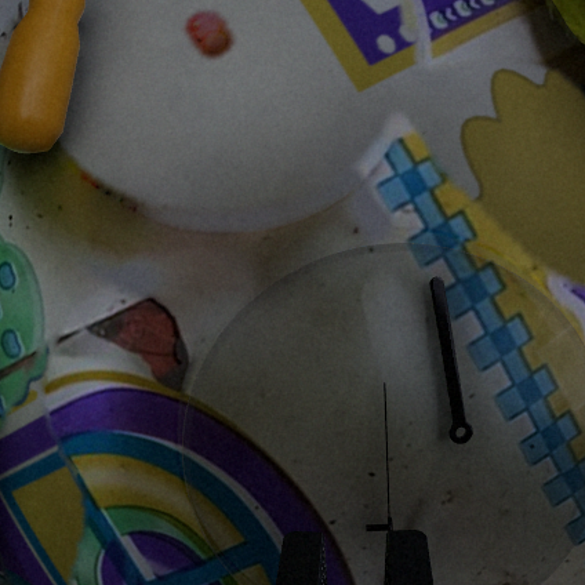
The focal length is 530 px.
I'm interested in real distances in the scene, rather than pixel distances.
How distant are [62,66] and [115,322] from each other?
0.251 ft

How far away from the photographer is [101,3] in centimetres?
15.2

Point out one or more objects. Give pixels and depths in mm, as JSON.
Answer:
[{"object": "orange handled screwdriver", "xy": [31, 97], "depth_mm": 130}]

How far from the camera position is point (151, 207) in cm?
14.8

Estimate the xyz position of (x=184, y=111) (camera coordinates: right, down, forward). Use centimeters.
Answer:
(-3.3, -5.3, 14.7)

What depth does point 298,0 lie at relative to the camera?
14.2 cm

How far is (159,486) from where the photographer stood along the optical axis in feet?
0.480

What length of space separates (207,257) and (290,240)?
2.4cm

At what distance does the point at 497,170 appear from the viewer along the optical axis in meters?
0.136

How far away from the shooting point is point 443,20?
5.34 inches

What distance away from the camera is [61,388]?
0.149m

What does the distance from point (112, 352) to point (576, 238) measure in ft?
0.452

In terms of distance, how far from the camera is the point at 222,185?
145 millimetres

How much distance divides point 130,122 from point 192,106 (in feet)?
0.067

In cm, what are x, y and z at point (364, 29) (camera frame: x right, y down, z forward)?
(2.0, -7.7, 13.9)
